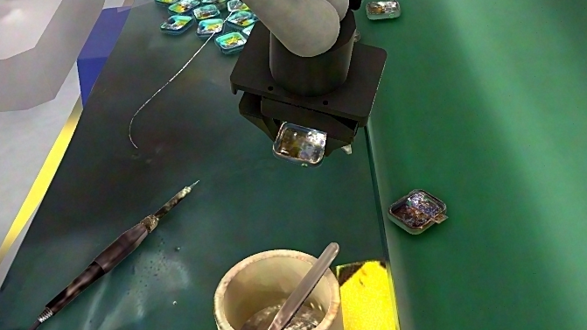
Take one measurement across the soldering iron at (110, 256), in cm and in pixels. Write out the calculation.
True size ~ 18.6 cm
Edges: (39, 319), (197, 181)
Size in the image = sqrt((197 - 39)**2 + (319 - 181)**2) = 210 px
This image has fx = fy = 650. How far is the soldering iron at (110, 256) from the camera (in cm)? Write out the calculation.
Depth = focal length * true size / size in the image = 650 * 18.6 / 210 = 57.6 cm
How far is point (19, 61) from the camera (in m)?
2.11
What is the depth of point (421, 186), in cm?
59.8
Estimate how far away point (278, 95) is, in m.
0.46
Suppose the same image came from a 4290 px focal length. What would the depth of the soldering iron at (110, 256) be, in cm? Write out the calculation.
Depth = focal length * true size / size in the image = 4290 * 18.6 / 210 = 380.0 cm
